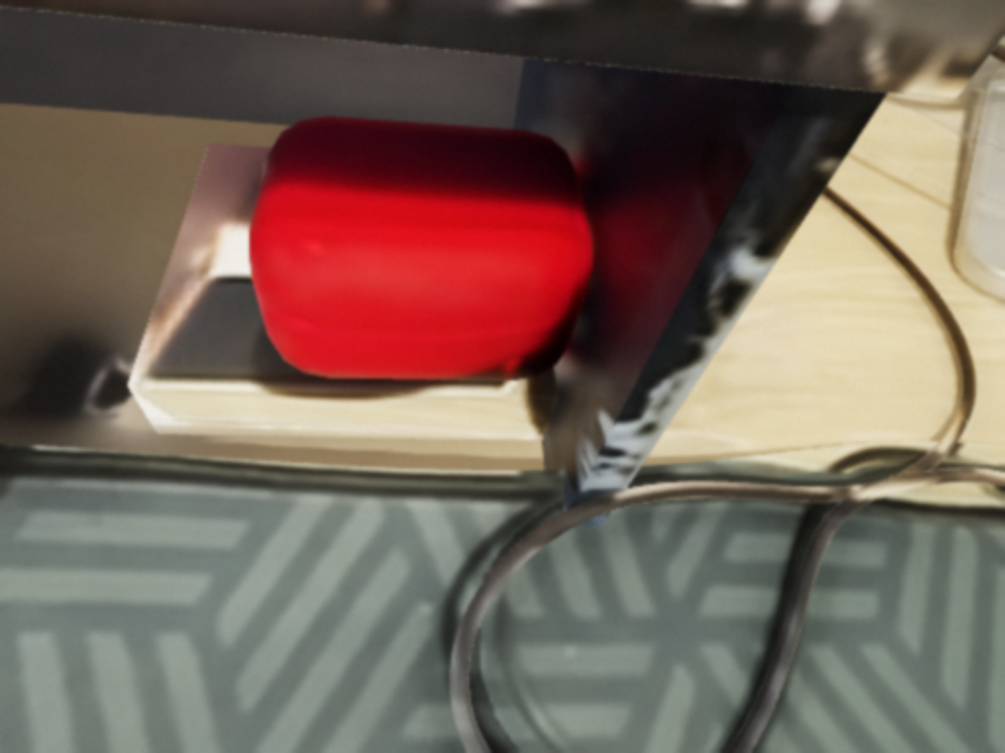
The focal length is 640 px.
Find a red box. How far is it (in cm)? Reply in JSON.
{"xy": [464, 206], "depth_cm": 11.0}
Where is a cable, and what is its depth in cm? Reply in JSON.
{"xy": [485, 591], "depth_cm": 11.4}
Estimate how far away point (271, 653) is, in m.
0.121
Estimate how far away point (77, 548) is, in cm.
12.2
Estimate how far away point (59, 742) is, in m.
0.110
